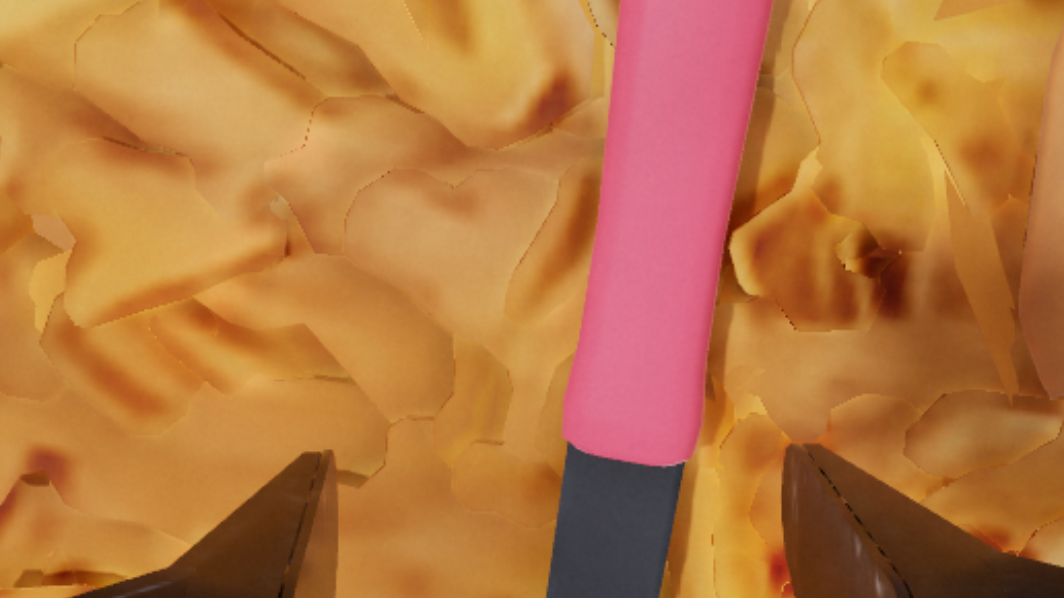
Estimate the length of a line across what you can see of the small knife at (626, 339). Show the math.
True size: about 1.6 cm
Edge pixels: (579, 332), (707, 353)
Size in the image = sqrt((707 - 579)^2 + (353 - 332)^2) = 130 px
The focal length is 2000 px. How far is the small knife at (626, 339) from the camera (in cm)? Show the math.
Distance from the camera = focal length * true size / size in the image = 2000 * 1.6 / 130 = 24.6 cm
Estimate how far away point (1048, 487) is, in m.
0.257
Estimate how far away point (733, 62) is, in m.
0.237
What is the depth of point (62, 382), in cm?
29.3
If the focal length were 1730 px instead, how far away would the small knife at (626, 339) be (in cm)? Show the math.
Distance from the camera = focal length * true size / size in the image = 1730 * 1.6 / 130 = 21.3 cm
